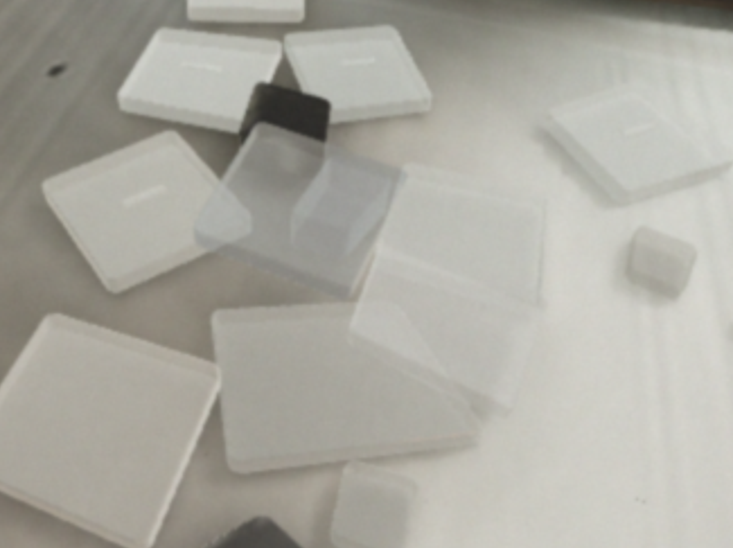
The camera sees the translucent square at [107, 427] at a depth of 12 cm.
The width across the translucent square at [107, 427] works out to 4 cm.
